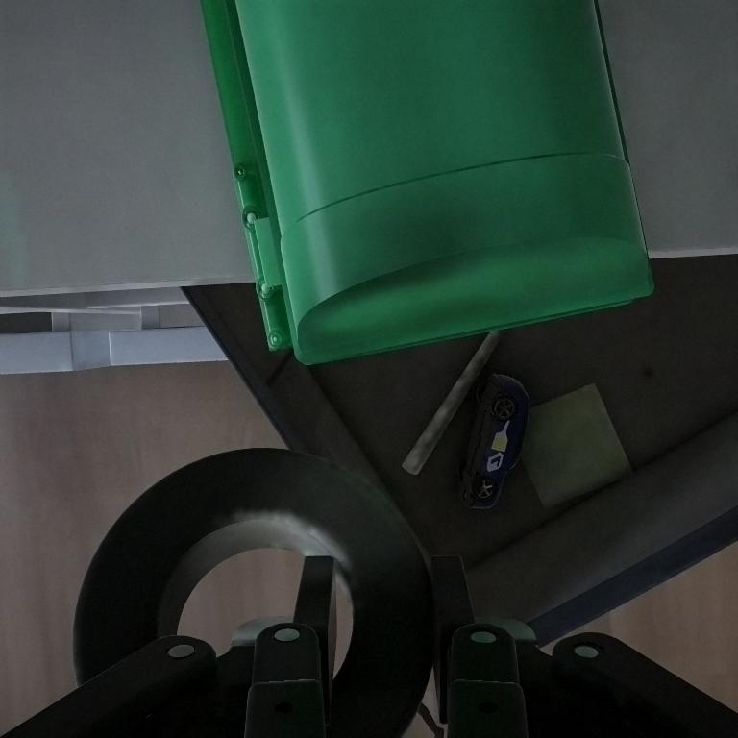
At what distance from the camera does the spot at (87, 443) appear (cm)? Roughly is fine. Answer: Estimated at 90 centimeters.
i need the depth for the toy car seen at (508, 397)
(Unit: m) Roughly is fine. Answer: It's about 0.43 meters away.
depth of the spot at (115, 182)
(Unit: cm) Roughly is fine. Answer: Approximately 26 centimeters.
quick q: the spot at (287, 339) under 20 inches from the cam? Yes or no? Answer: yes
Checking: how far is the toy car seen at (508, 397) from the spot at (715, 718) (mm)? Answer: That's roughly 294 millimeters.
